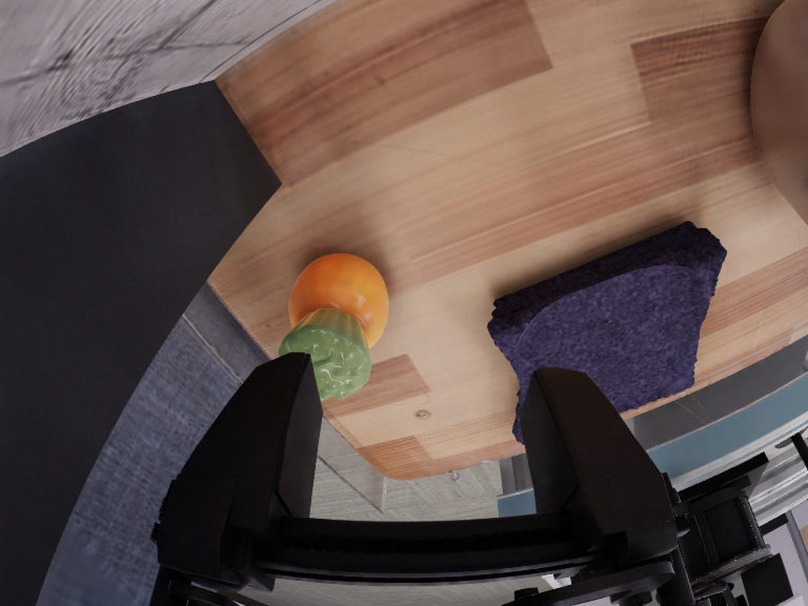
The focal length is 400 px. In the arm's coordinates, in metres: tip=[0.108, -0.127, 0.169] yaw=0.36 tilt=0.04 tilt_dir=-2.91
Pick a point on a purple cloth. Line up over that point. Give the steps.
Purple cloth: pixel (664, 286)
Going straight down, the gripper lands at: (422, 244)
Offset right in the picture: about 0.096 m
Offset up in the picture: about -0.004 m
Picture right, in the arm's axes = (cos(yaw), sin(yaw)) = (cos(0.36), sin(0.36)) = (0.936, 0.352)
Picture up, in the arm's axes = (-sin(yaw), cos(yaw)) = (-0.352, 0.936)
Move = offset right * picture right + offset up * picture up = 0.096 * (0.936, 0.352) + (-0.004) * (-0.352, 0.936) = (0.091, 0.030) m
New position = tip + move = (0.108, -0.127) + (0.091, 0.030) = (0.199, -0.097) m
Distance to move = sqrt(0.091^2 + 0.030^2) = 0.096 m
Lined up before moving (within 0.02 m)? 0.096 >= 0.02, so no
